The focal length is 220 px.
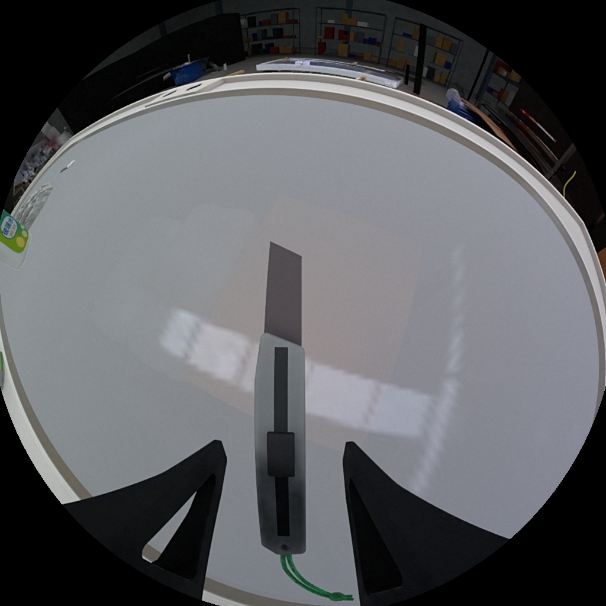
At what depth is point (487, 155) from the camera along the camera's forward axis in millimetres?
183

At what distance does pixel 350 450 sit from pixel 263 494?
5.0 centimetres

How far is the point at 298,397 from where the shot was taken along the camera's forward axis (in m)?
0.09

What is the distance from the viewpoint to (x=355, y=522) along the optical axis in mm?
44

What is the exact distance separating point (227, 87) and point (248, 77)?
5.3 cm

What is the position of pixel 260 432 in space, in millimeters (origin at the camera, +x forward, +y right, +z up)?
(81, -18, -56)

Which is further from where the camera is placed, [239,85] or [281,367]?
[239,85]

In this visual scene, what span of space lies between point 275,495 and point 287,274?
0.11m

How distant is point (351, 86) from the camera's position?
24.1 cm

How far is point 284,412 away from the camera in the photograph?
0.08 m

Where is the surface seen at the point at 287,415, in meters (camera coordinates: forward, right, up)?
(0.084, -0.006, -0.048)

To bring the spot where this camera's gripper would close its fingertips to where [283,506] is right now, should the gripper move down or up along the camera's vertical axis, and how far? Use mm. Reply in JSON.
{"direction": "down", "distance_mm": 32}

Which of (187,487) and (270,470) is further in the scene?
(270,470)

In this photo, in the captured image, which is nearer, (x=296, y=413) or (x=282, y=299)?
(x=296, y=413)

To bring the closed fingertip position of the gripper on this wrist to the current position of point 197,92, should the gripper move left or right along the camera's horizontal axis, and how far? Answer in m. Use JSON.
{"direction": "left", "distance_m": 0.192}

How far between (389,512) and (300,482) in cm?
6.0

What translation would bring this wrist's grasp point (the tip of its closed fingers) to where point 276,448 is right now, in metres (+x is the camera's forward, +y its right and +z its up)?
(0.004, -0.003, 0.000)

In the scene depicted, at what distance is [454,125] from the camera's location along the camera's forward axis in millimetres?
216

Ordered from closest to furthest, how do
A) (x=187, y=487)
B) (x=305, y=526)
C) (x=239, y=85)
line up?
1. (x=187, y=487)
2. (x=305, y=526)
3. (x=239, y=85)

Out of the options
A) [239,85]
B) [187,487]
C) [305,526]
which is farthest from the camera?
[239,85]

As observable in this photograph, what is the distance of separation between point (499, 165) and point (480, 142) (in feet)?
0.21

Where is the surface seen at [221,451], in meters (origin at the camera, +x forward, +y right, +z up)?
(0.070, -0.034, -0.061)

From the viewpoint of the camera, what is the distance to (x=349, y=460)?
0.06 meters

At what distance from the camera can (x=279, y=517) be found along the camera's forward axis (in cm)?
6.5

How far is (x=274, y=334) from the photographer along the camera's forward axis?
0.333ft

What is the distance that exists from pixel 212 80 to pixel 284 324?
55.0 cm

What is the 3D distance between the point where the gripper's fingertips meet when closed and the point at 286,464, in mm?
7
